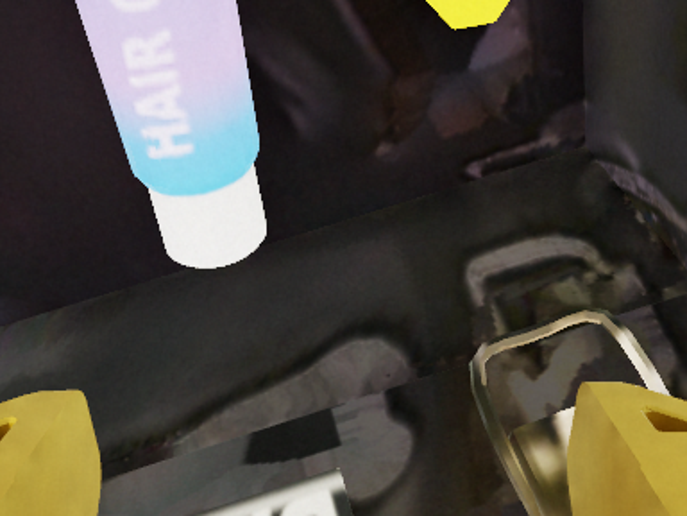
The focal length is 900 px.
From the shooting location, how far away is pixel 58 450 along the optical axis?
8.8cm

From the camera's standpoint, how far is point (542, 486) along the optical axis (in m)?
0.136

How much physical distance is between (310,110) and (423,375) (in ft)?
0.212

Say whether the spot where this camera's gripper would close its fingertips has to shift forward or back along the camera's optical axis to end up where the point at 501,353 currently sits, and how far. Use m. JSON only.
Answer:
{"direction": "forward", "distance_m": 0.084}

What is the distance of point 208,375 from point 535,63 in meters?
0.104

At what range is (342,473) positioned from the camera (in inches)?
6.70

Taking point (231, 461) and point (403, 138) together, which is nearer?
point (231, 461)

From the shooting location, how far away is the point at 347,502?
16.4 centimetres

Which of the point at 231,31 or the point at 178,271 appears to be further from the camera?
the point at 178,271

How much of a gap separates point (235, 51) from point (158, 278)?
0.077 metres

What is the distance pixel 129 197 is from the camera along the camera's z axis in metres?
0.208

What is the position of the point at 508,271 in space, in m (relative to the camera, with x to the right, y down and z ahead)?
(0.038, 0.003, 0.208)

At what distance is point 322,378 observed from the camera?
19.5cm

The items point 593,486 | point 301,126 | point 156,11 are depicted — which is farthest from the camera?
point 301,126

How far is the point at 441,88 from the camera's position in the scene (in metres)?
0.209

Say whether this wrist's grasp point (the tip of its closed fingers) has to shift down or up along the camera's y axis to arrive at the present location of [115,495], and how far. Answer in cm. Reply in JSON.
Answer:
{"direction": "down", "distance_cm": 2.9}

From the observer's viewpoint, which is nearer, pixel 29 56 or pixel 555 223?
pixel 29 56

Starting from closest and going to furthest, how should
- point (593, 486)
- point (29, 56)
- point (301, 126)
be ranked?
point (593, 486)
point (29, 56)
point (301, 126)

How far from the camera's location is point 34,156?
19.6 centimetres

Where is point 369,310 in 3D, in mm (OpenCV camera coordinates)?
(6, 12, 207)

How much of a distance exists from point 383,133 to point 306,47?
30 mm

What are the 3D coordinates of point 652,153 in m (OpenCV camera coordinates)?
(0.065, -0.022, 0.191)

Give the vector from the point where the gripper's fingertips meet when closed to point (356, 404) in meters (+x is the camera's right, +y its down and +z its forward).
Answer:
(0.004, 0.012, 0.082)

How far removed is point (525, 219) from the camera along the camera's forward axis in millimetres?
220

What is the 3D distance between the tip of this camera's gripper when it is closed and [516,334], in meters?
0.063

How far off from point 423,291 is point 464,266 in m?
0.012
